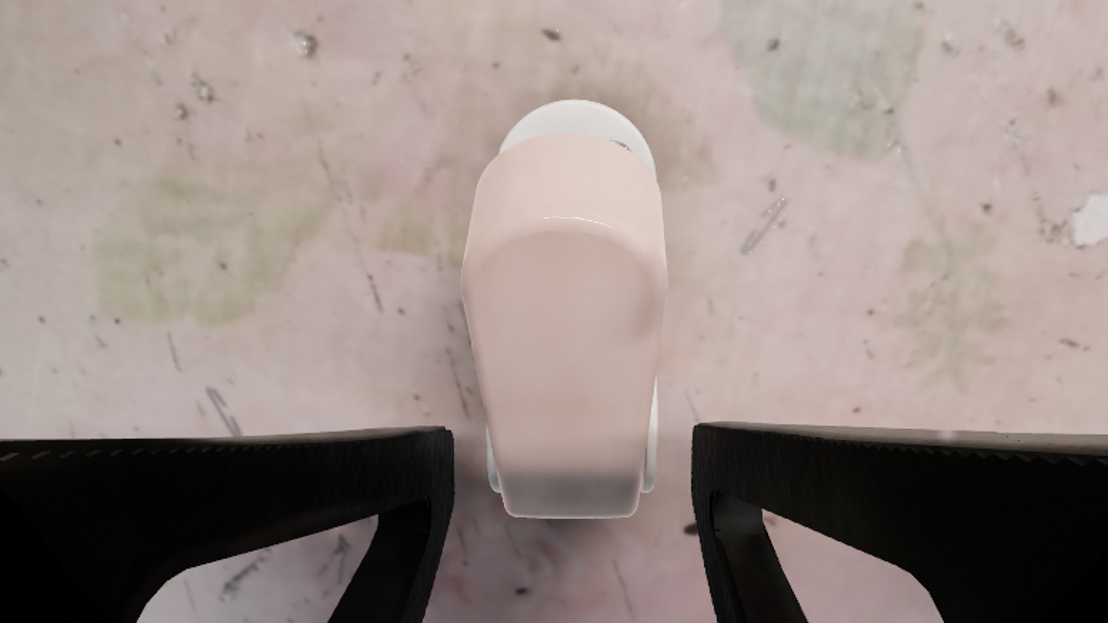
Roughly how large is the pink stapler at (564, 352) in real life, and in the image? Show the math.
Physical size ≈ 6.4 cm
Edges: (564, 100), (564, 518)
Size in the image = 518 - 100 = 418 px
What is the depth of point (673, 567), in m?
0.123
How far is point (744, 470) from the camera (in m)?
0.061
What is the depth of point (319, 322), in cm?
10.6
